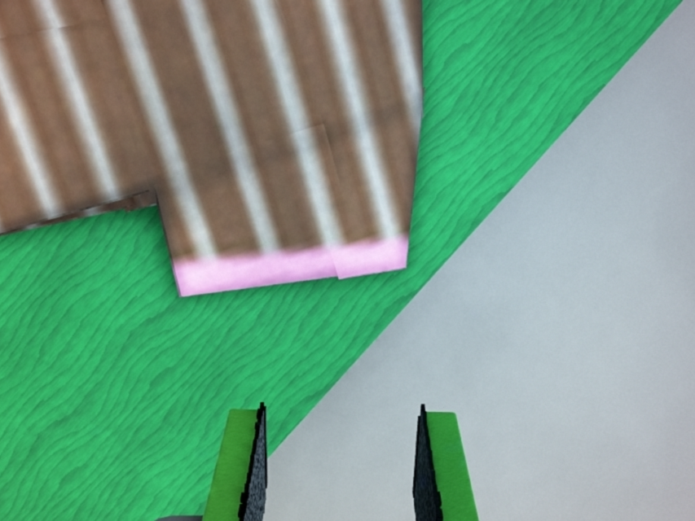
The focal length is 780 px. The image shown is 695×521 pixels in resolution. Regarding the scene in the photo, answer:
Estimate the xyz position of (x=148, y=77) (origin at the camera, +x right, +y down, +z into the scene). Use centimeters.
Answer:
(-7.8, -7.2, 30.6)

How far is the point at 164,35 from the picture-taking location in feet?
0.996

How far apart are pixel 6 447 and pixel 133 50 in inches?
7.36

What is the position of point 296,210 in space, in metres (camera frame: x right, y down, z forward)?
(-0.022, -0.021, 0.332)

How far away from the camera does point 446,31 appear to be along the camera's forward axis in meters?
0.333

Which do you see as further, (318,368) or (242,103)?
(318,368)

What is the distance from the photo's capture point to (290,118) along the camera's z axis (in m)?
0.320

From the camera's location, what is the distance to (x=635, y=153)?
46.7cm

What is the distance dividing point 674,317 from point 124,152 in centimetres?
35.7

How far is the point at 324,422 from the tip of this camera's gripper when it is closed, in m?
0.319

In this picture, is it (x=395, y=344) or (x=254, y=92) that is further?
(x=395, y=344)

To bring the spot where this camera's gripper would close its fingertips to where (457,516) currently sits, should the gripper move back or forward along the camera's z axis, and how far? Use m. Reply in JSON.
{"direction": "back", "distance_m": 0.033}

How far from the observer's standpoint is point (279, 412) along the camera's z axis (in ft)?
1.199

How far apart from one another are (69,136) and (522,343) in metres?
0.300

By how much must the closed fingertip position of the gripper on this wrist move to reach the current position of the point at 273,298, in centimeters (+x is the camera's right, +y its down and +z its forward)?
(-3.2, -2.5, 18.4)

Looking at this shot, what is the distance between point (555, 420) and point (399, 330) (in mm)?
122

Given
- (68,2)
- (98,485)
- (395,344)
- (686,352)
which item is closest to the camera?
(68,2)

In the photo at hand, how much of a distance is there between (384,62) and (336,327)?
0.393 ft

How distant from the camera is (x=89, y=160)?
12.29 inches

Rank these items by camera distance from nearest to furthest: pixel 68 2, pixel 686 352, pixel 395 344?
1. pixel 68 2
2. pixel 395 344
3. pixel 686 352

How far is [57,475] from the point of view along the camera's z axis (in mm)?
357

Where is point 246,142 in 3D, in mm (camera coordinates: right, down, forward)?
(-41, -48, 319)

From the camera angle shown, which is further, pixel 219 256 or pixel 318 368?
pixel 318 368

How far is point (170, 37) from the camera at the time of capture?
30.4cm

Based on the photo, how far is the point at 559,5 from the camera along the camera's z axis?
338 mm

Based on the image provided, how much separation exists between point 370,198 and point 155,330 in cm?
11.2

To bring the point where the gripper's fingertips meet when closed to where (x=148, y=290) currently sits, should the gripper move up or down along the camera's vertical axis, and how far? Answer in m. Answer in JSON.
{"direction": "up", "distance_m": 0.029}
